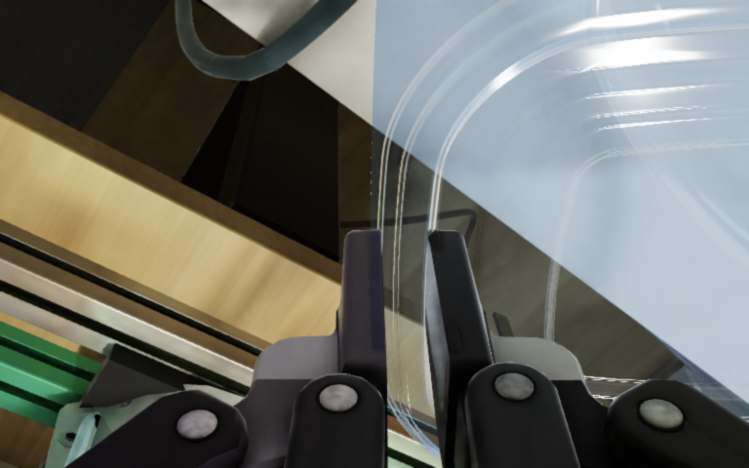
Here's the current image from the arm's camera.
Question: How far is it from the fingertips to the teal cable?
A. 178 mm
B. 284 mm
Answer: A. 178 mm

